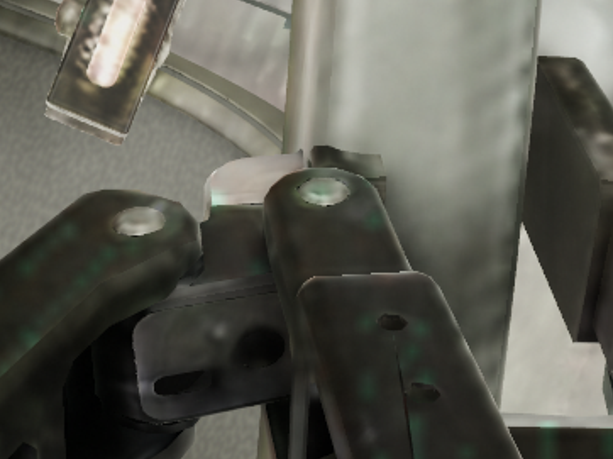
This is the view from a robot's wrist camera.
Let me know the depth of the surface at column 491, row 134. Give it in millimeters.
The surface at column 491, row 134 is at a depth of 142 millimeters.
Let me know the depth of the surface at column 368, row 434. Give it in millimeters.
The surface at column 368, row 434 is at a depth of 90 millimeters.
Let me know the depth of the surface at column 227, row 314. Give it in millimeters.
The surface at column 227, row 314 is at a depth of 123 millimeters.
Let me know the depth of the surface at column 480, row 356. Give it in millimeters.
The surface at column 480, row 356 is at a depth of 146 millimeters.
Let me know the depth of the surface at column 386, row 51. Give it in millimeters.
The surface at column 386, row 51 is at a depth of 139 millimeters.
